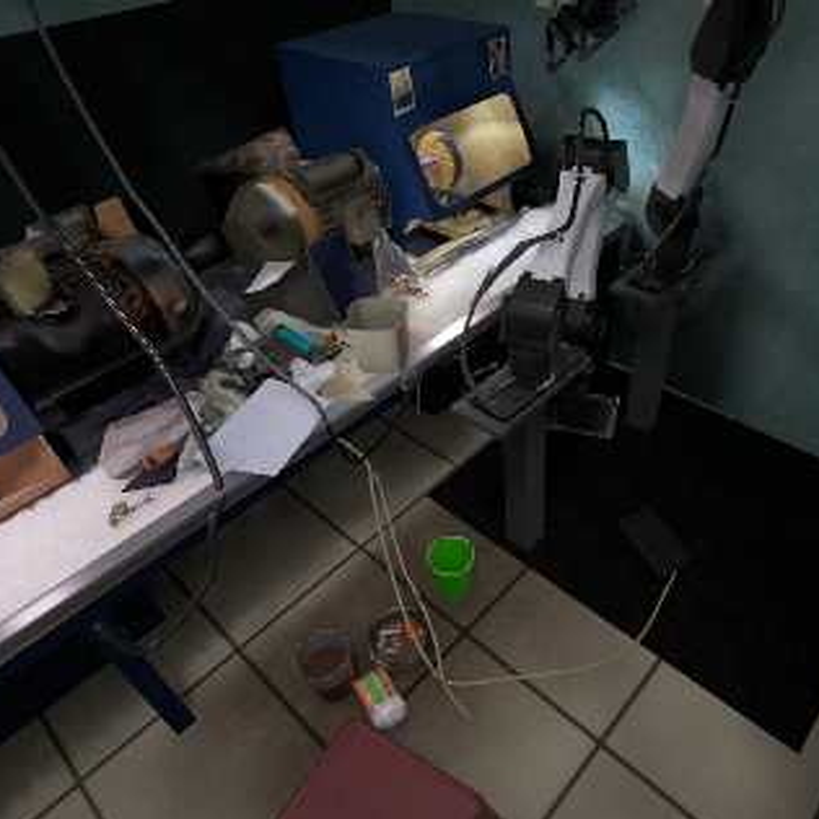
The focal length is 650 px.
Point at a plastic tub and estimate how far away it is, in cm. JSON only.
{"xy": [371, 348], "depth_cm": 100.7}
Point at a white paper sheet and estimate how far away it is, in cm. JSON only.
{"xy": [247, 436], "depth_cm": 92.9}
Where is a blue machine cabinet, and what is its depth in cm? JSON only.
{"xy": [491, 133], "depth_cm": 122.0}
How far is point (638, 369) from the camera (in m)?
1.350
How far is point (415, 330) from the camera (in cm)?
113.2
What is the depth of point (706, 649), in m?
1.077
